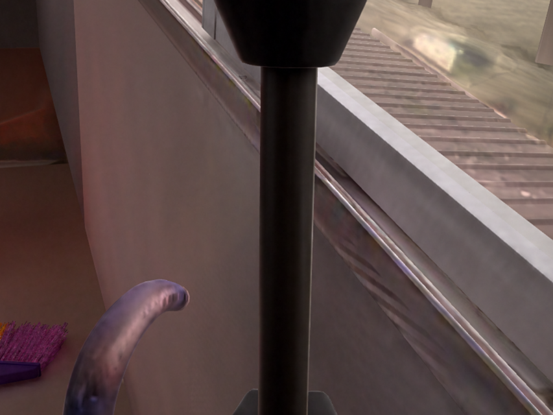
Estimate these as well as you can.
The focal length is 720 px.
The blue dustpan @ (x=89, y=389) sits 36.2 centimetres from the camera.
The real-world distance between the purple brush @ (x=22, y=366) and the blue dustpan @ (x=89, y=389) is approximately 115.2 centimetres.
Between point (x=424, y=385) and point (x=105, y=97), the distance is 107.4 centimetres.
The distance from the camera to the purple brush @ (x=22, y=366) is 141.8 centimetres.
From the lens, point (x=434, y=329) is about 32.0 centimetres away.
